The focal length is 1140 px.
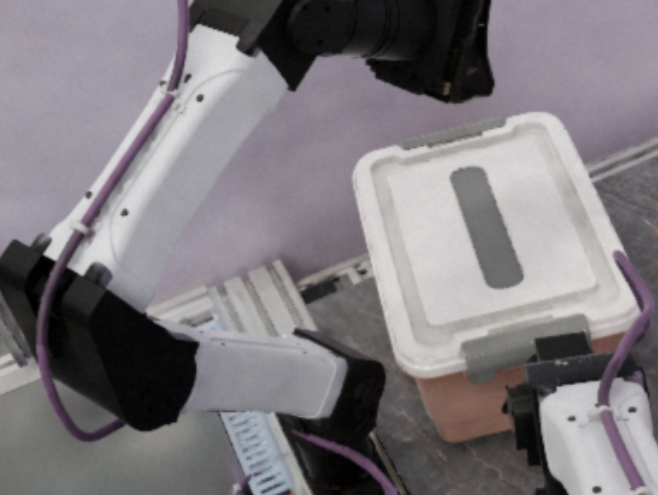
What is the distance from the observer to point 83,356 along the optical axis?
0.70 metres

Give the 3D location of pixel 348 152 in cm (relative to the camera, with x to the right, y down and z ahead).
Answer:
(2.2, -10.2, 123.2)

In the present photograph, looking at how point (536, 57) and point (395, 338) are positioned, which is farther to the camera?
point (536, 57)

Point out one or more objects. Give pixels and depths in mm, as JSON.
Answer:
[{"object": "white plastic lid", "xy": [491, 216], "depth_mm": 1043}]

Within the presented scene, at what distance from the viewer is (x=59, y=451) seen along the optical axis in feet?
3.74

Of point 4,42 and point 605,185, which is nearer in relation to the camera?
point 4,42

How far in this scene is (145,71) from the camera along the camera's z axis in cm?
109.0

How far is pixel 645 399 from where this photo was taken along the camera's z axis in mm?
654

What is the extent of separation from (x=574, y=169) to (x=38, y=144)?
0.51 meters

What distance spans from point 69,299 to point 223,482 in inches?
17.45

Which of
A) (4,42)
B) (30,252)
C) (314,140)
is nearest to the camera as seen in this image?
(30,252)

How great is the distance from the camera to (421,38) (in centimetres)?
84.9

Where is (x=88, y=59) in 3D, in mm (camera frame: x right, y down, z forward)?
(-220, -172, 1062)

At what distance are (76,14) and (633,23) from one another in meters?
0.60

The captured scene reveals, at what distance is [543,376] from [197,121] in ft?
0.87

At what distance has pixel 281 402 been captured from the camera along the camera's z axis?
0.89m

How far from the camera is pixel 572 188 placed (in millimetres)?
1055

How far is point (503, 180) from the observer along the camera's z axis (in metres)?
1.07
